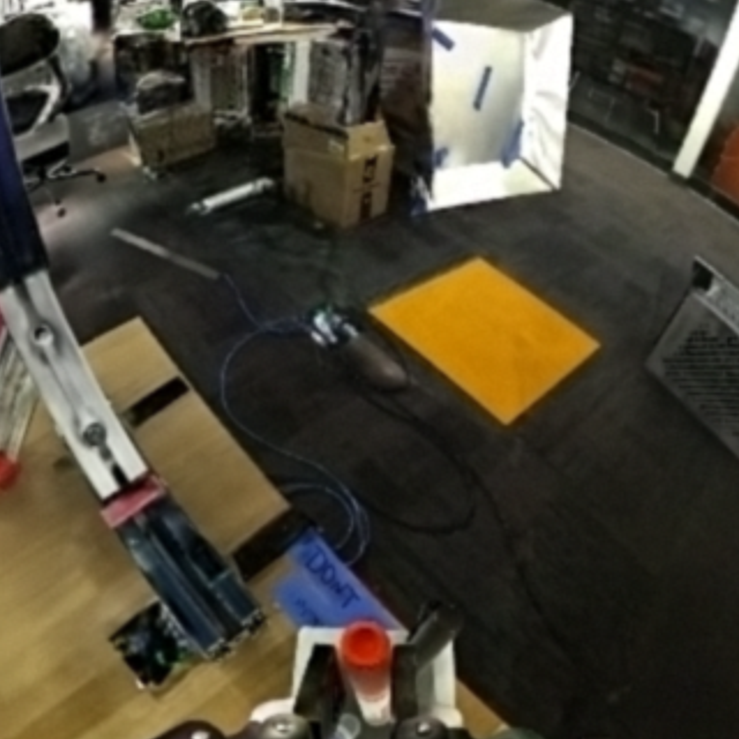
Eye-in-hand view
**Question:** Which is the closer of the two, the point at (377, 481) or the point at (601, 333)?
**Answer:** The point at (377, 481)

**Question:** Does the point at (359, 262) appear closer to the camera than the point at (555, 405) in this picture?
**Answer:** No

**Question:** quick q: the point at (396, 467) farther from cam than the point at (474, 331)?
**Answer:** No

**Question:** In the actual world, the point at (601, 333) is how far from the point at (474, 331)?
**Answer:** 0.53 meters

